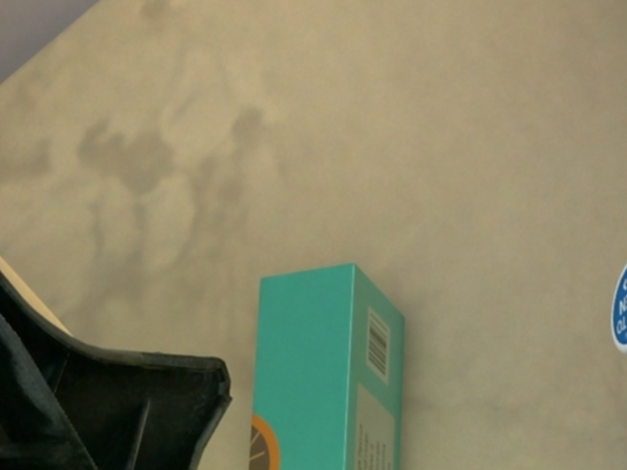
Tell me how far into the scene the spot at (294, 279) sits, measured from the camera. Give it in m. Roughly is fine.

1.3 meters

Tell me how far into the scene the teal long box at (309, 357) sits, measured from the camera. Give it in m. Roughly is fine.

1.3 meters

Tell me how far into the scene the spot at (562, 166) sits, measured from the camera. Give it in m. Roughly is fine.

1.3 meters

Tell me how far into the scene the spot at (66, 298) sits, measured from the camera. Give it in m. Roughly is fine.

1.4 meters

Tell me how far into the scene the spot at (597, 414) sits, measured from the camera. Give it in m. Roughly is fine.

1.3 meters

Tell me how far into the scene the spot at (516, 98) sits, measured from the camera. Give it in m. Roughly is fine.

1.4 meters

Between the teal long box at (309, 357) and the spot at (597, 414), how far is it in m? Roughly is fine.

0.1 meters

